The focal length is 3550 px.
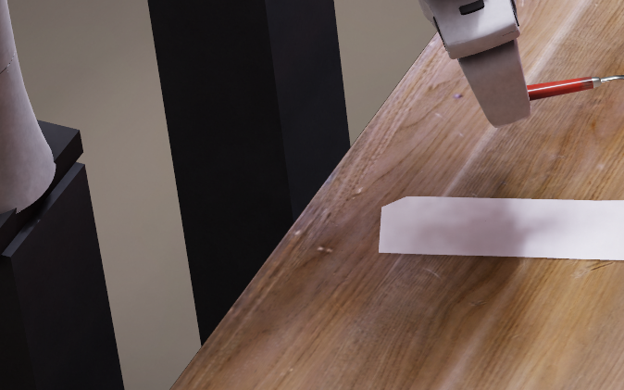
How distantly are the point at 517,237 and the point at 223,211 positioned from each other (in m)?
0.709

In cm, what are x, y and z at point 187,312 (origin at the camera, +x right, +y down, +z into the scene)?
(-15.6, 14.7, 444.8)

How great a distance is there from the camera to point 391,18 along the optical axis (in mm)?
4879

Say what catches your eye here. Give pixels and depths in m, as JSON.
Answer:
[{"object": "white paper strip", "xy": [459, 232], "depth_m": 3.171}, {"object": "fork", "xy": [559, 89], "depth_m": 3.126}]

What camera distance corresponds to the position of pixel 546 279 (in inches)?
122.60

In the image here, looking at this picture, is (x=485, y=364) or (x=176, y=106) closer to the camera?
(x=485, y=364)

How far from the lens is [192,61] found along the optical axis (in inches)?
145.20

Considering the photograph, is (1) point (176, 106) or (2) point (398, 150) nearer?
(2) point (398, 150)

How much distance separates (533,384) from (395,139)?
363 mm

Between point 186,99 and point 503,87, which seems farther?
point 186,99

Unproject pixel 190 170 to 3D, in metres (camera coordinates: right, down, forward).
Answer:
(-0.130, -0.026, 3.794)

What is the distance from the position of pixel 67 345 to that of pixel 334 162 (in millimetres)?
576

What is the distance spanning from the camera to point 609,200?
3.188 m

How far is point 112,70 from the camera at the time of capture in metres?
4.847

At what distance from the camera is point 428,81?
10.982 ft

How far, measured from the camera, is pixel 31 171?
3.225 m

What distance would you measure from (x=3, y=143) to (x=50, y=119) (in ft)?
5.212

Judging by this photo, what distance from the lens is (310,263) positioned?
316.1 centimetres
